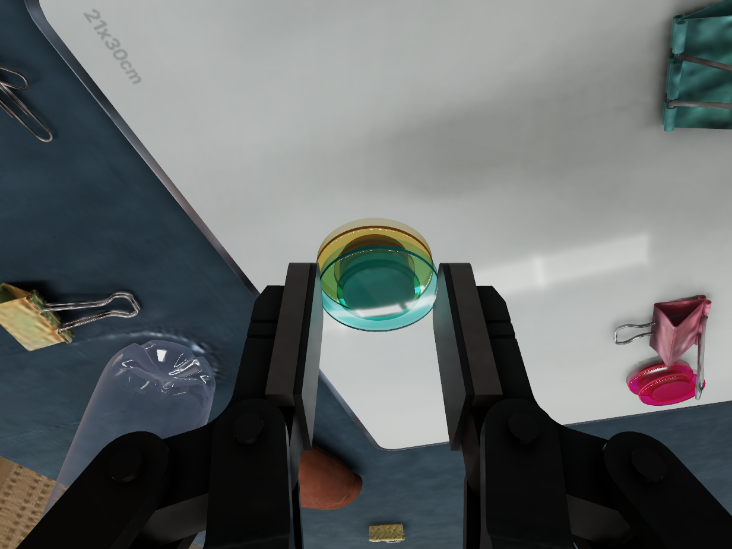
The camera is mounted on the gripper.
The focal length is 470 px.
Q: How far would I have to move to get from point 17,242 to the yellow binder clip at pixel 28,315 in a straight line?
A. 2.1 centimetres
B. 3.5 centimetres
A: B
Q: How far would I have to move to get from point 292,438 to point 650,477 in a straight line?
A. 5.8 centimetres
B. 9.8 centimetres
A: A
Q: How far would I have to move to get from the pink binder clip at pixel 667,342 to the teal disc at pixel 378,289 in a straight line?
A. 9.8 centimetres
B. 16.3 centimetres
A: B
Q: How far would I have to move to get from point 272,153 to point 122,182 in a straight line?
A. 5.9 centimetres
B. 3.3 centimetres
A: A
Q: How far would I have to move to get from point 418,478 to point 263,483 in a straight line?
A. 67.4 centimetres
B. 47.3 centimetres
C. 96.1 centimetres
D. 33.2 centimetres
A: D
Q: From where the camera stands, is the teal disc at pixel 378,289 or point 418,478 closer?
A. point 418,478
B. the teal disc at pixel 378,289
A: B
